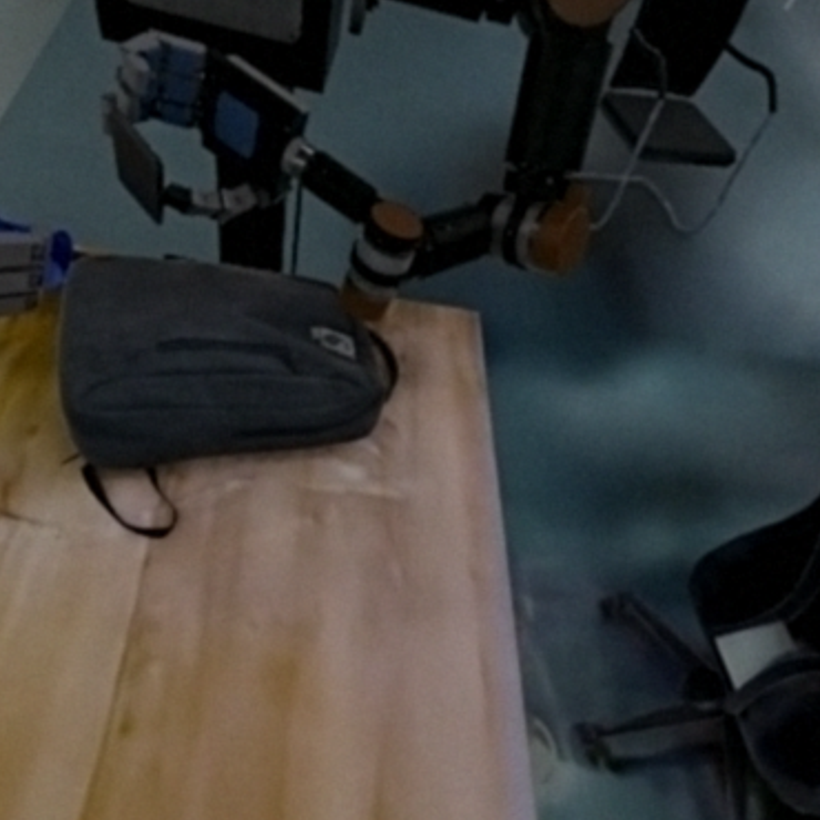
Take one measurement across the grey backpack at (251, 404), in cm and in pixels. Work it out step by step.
Real size ≈ 41.2 cm
Endpoints: (57, 390), (381, 415)
Size in pixels = √((381 − 57)² + (415 − 390)²) = 325 px
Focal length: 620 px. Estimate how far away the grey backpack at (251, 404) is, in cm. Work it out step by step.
Distance from the camera = focal length × real size / size in pixels = 620 × 41.2 / 325 = 78.6 cm
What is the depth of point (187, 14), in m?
0.801
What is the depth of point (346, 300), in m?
0.801
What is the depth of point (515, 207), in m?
0.852
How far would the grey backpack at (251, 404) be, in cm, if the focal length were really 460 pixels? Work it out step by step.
Distance from the camera = focal length × real size / size in pixels = 460 × 41.2 / 325 = 58.3 cm
